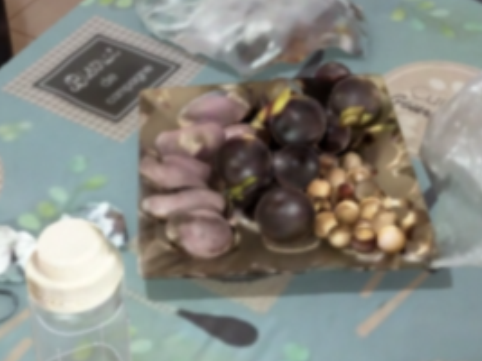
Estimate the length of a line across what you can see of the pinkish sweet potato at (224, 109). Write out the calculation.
True size ≈ 7.8 cm
Edges: (178, 109), (252, 109)
Size in the image = 252 − 178 = 74 px
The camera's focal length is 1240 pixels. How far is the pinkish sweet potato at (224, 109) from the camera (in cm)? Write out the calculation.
Depth = focal length × true size / size in the image = 1240 × 7.8 / 74 = 130.7 cm
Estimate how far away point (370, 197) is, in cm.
125.3
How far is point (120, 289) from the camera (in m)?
0.91
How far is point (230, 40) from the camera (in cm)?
140.7
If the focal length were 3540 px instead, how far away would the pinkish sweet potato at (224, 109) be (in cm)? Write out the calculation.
Depth = focal length × true size / size in the image = 3540 × 7.8 / 74 = 373.1 cm
